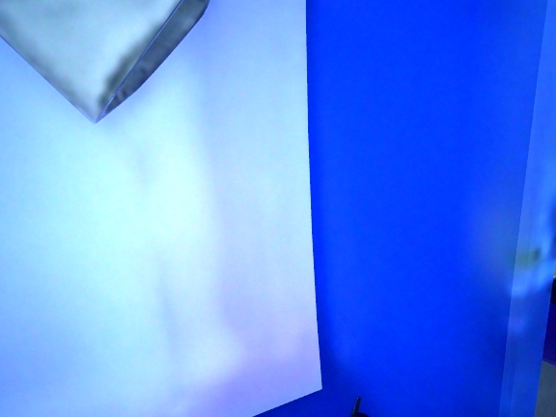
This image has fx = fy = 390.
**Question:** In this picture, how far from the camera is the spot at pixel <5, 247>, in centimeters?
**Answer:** Its depth is about 16.3 centimeters.

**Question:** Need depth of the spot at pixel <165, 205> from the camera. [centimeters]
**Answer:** Roughly 18.0 centimeters.

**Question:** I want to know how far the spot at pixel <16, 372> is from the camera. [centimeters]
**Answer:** I'd say 17.7 centimeters.

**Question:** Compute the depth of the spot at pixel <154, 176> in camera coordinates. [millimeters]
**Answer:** Somewhere near 175 millimeters.

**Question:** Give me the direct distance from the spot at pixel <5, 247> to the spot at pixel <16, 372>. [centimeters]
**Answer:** Around 5.9 centimeters, point to point.

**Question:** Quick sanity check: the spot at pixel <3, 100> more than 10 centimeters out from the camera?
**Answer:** Yes.

